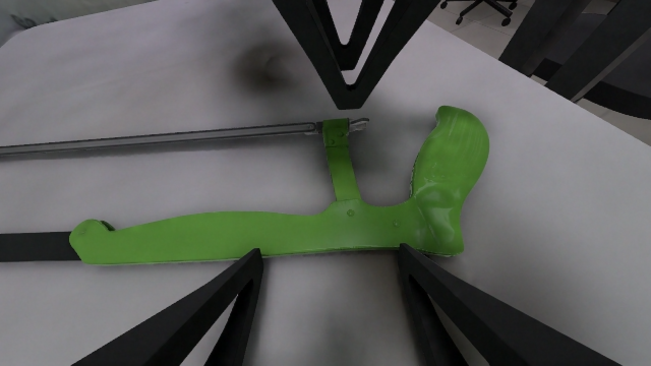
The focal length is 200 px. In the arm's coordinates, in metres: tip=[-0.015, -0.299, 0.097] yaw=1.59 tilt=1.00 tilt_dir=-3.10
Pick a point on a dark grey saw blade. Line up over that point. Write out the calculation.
Dark grey saw blade: at (80, 145)
Going straight down, the gripper lands at: (330, 259)
Error right in the image: about -0.210 m
Error up in the image: about 0.097 m
Image right, in the arm's axes = (cos(yaw), sin(yaw)) = (cos(1.59), sin(1.59)) = (-0.019, 1.000)
Image up, in the arm's axes = (-sin(yaw), cos(yaw)) = (-1.000, -0.019)
Move = error right * image right + error up * image up = -0.210 * (-0.019, 1.000) + 0.097 * (-1.000, -0.019) = (-0.093, -0.212) m
New position = tip + move = (-0.015, -0.299) + (-0.093, -0.212) = (-0.108, -0.511) m
Length of the move = sqrt((-0.093)^2 + (-0.212)^2) = 0.232 m
Already lined up (within 0.02 m)? 0.232 >= 0.02, so no
